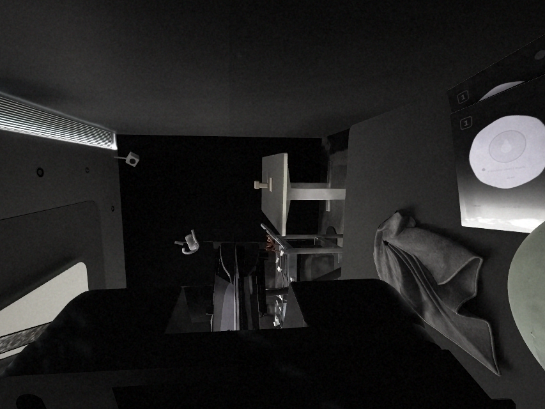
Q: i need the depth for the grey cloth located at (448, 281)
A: 40.1 centimetres.
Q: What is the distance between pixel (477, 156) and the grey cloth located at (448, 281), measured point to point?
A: 18.7 centimetres.
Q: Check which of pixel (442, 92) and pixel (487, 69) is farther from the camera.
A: Pixel (442, 92).
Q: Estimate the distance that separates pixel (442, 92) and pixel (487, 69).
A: 9.2 centimetres.
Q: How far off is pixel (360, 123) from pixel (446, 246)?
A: 40.3 centimetres.
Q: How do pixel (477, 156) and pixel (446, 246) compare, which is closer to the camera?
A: Pixel (477, 156).
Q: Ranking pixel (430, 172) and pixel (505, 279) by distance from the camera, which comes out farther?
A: Pixel (430, 172).
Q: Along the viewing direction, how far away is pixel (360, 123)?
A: 69.0 centimetres.
